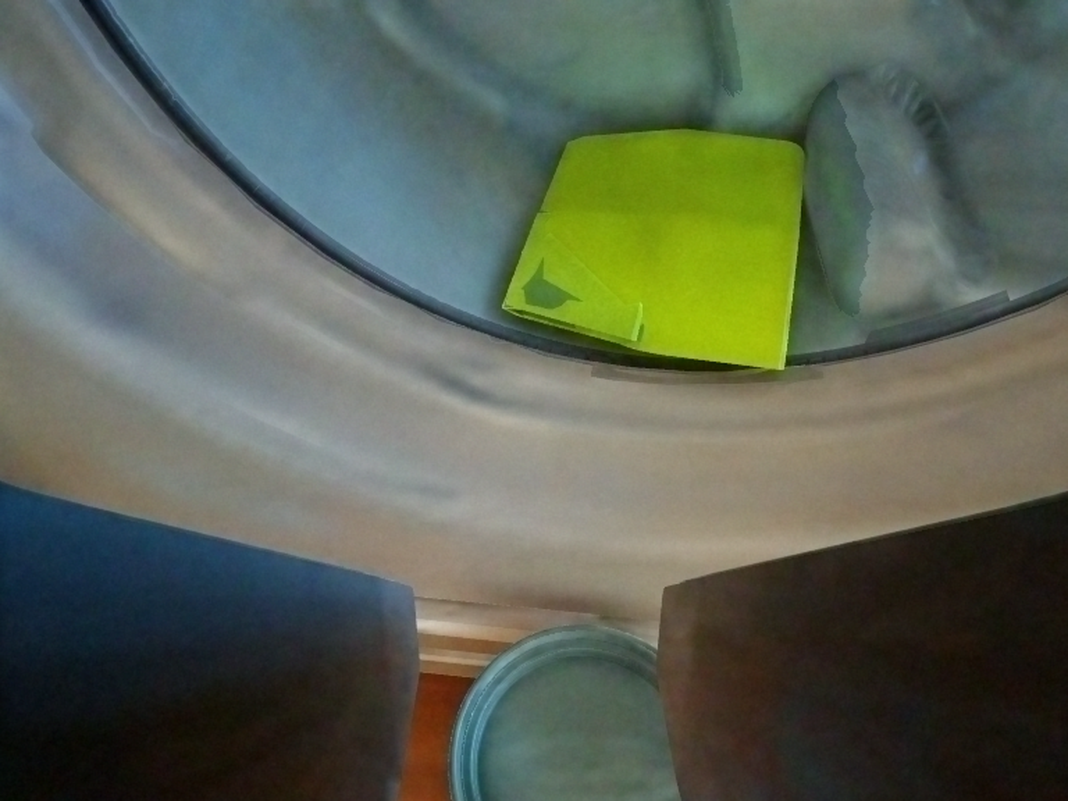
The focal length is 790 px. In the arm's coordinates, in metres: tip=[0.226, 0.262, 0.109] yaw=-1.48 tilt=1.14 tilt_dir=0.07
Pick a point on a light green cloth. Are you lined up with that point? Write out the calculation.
Light green cloth: at (677, 282)
Where the gripper would land, going straight down: below the picture
Gap right in the picture ≈ 0.037 m
Gap up in the picture ≈ 0.108 m
Picture right, in the arm's axes = (cos(yaw), sin(yaw)) = (cos(-1.48), sin(-1.48)) = (0.091, -0.996)
Picture up, in the arm's axes = (-sin(yaw), cos(yaw)) = (0.996, 0.091)
Move = gap right · picture right + gap up · picture up = 0.037 · (0.091, -0.996) + 0.108 · (0.996, 0.091) = (0.111, -0.027) m
New position = tip + move = (0.226, 0.262) + (0.111, -0.027) = (0.337, 0.235) m
Distance to move = √(0.111² + (-0.027)²) = 0.114 m
Lined up (within 0.02 m)? 0.114 ≥ 0.02, so no
